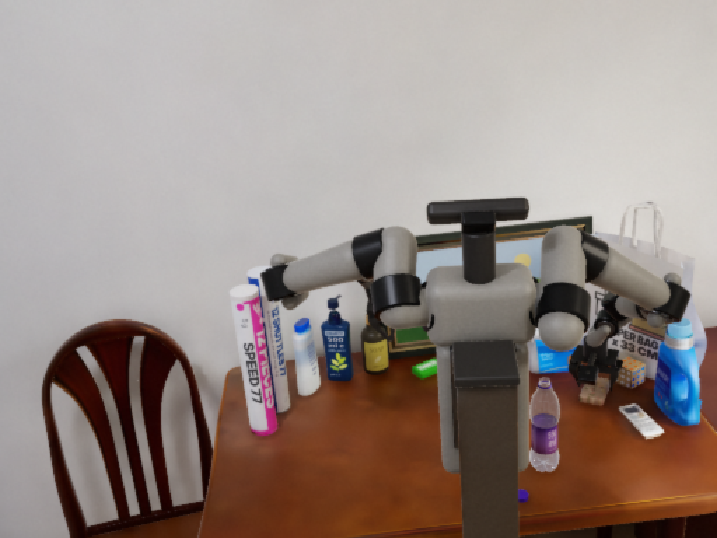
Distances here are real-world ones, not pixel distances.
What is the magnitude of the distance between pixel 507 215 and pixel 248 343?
76.4 cm

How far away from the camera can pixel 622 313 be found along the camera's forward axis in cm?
189.9

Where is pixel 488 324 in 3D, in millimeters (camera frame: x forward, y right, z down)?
(1515, 234, 100)

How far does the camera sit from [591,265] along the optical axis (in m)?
1.558

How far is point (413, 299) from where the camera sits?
1.518 meters

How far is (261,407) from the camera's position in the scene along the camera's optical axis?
79.99 inches

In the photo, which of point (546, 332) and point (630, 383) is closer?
point (546, 332)

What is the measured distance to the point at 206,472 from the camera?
232.4 centimetres

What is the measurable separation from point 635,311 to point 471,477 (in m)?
0.591

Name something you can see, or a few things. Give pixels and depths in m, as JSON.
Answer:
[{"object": "white remote control", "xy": [635, 419], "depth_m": 1.978}, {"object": "white pink shuttlecock tube", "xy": [265, 409], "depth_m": 2.038}, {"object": "dining chair", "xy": [153, 376], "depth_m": 2.245}, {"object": "white toiletry bottle", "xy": [305, 380], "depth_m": 2.198}, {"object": "clear water bottle", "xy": [548, 423], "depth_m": 1.788}, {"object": "dark blue pump bottle", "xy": [336, 356], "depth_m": 2.233}]

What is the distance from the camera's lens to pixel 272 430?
2071mm

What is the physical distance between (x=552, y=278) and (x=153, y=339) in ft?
3.792

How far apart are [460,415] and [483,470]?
0.122 m

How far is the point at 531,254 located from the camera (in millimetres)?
2303

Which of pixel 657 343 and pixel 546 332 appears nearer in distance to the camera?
pixel 546 332

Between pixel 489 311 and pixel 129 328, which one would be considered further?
pixel 129 328

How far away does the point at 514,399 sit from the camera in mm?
1411

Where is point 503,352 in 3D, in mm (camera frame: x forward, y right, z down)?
(1462, 253, 145)
